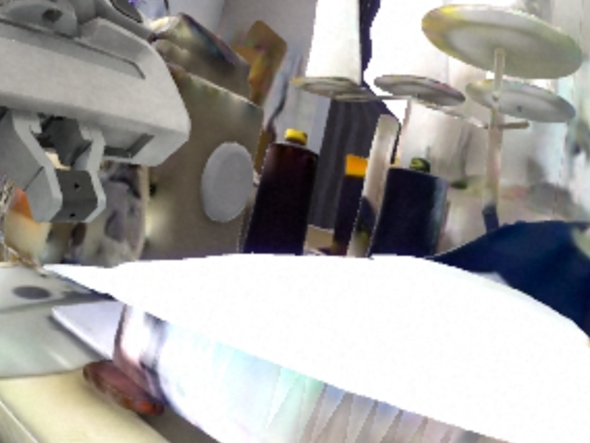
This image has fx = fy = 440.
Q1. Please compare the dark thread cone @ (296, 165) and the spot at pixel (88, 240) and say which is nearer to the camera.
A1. the spot at pixel (88, 240)

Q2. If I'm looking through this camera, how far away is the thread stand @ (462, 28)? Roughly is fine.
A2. 28 cm

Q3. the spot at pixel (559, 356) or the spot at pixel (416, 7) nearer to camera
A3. the spot at pixel (559, 356)

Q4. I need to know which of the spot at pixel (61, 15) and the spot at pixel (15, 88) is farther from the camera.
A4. the spot at pixel (61, 15)

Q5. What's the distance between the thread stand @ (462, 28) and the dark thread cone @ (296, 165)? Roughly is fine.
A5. 31 cm

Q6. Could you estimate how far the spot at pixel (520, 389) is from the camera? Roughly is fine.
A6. 14 cm

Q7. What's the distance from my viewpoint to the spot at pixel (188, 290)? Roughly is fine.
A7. 18 cm

